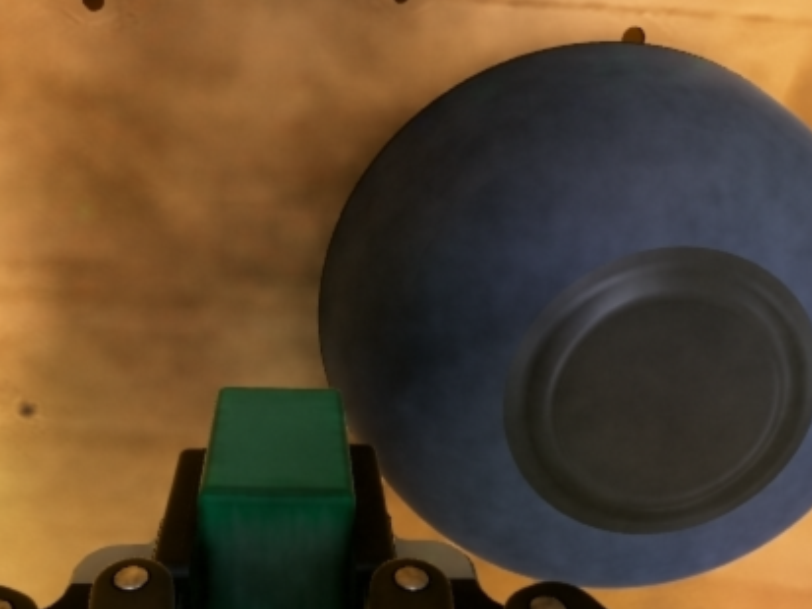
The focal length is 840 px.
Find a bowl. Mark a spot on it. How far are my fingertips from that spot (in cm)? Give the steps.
Where the fingertips would meet: at (278, 485), depth ≈ 16.8 cm
Bowl: at (624, 240), depth ≈ 20.0 cm
Forward = object depth − fingertip depth = 20.0 − 16.8 = 3.2 cm
Right of the fingertips ≈ 8.2 cm
Down from the fingertips ≈ -5.1 cm
Total distance = √(forward² + right² + down²) = √(3.2² + 8.2² + (-5.1)²) = 10.2 cm
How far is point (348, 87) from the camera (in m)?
0.252
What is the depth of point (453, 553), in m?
0.136
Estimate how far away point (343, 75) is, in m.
0.250
